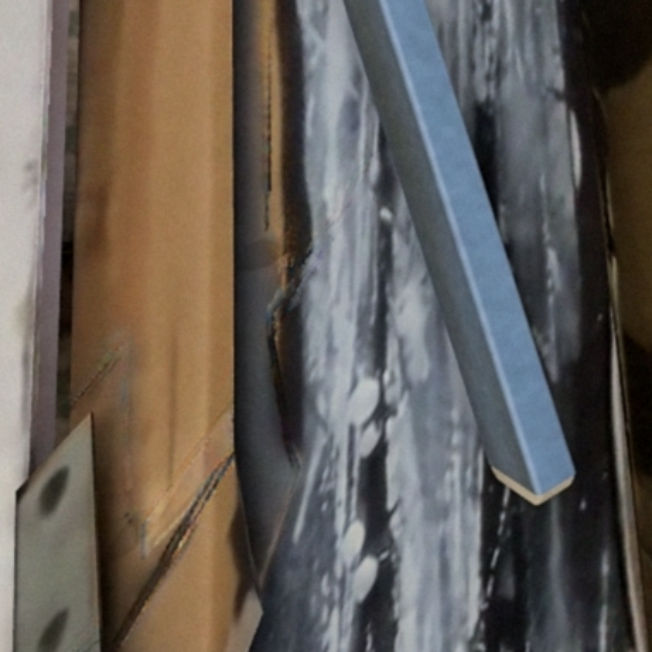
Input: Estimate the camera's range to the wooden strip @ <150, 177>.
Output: 159 millimetres
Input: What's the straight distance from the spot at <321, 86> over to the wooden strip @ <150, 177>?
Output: 69 millimetres
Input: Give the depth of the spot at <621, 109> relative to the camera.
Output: 190 millimetres
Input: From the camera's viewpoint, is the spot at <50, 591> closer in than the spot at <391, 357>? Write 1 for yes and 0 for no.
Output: 1
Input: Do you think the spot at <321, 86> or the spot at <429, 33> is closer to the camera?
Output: the spot at <429, 33>
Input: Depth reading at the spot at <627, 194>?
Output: 196 millimetres
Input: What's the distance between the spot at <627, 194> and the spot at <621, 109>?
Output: 39 millimetres
